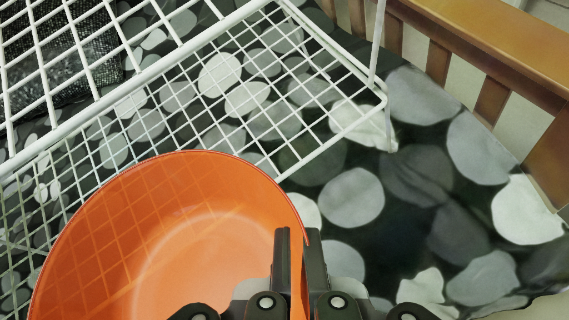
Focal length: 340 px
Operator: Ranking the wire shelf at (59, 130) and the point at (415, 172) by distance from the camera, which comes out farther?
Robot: the point at (415, 172)
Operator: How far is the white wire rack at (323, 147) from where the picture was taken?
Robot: 35.1 cm
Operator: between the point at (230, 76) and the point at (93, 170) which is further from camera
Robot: the point at (230, 76)
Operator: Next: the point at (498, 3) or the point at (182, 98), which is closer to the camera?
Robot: the point at (498, 3)
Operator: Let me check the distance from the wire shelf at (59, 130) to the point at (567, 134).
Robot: 48.3 cm
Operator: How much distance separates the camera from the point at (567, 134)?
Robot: 38.1 cm
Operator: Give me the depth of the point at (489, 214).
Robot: 47.9 cm
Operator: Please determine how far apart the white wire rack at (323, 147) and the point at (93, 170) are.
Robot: 29.3 cm
